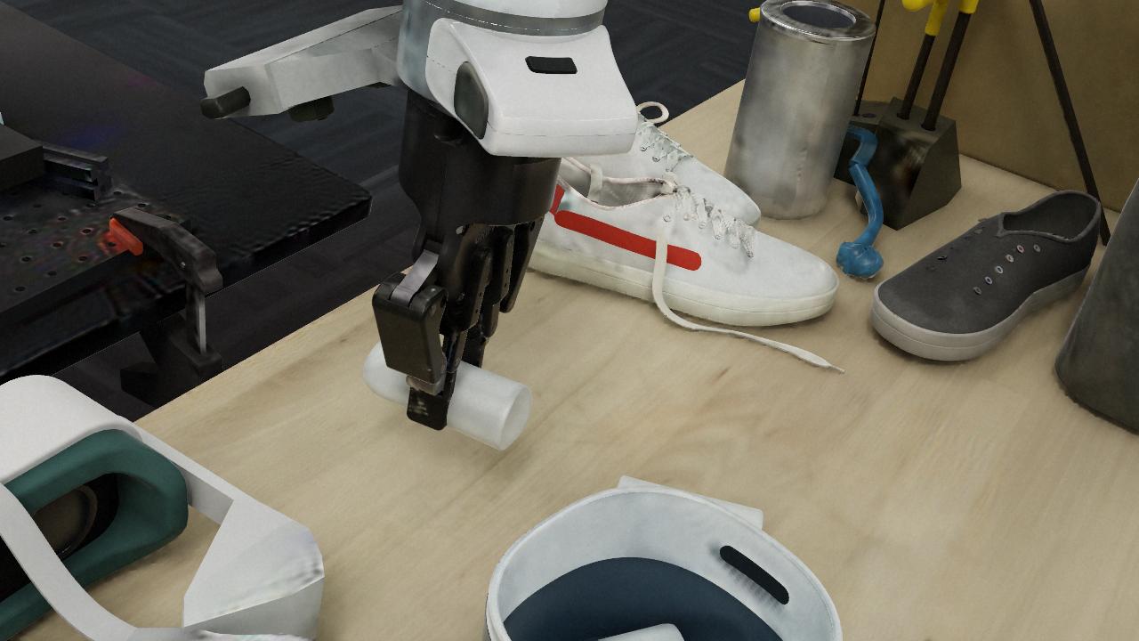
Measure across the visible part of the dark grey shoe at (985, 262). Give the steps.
True span ≈ 7.9 cm
Endpoints: (965, 231), (1022, 320)
Span in the image = √((1022 - 965)² + (320 - 231)²) = 106 px
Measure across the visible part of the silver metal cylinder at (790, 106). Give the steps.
True span ≈ 8.8 cm
Endpoints: (741, 95), (849, 119)
Span in the image = √((849 - 741)² + (119 - 95)²) = 111 px
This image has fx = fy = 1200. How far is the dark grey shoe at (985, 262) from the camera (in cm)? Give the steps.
Depth = focal length · true span / span in the image = 1200 · 7.9 / 106 = 89.4 cm
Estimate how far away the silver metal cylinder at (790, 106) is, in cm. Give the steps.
Depth = focal length · true span / span in the image = 1200 · 8.8 / 111 = 95.1 cm
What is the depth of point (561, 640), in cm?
57.0
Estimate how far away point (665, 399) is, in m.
0.761
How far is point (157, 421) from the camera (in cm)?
67.6
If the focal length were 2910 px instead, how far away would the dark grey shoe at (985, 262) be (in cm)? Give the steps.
Depth = focal length · true span / span in the image = 2910 · 7.9 / 106 = 216.9 cm
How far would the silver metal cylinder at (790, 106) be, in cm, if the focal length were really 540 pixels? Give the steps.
Depth = focal length · true span / span in the image = 540 · 8.8 / 111 = 42.8 cm
